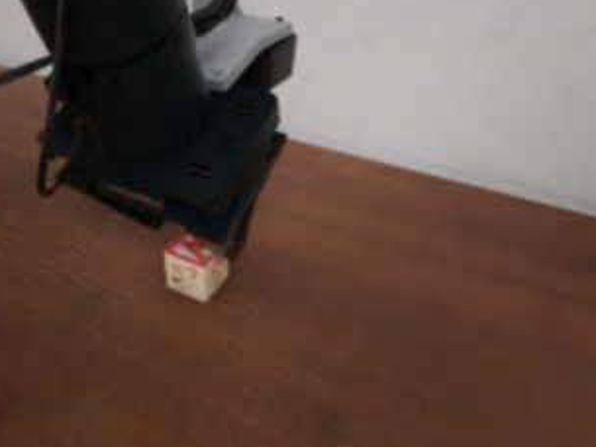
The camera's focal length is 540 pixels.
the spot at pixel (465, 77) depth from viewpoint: 0.42 meters
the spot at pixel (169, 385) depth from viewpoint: 0.29 meters
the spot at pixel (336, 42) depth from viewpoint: 0.44 meters
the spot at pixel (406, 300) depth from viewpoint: 0.36 meters
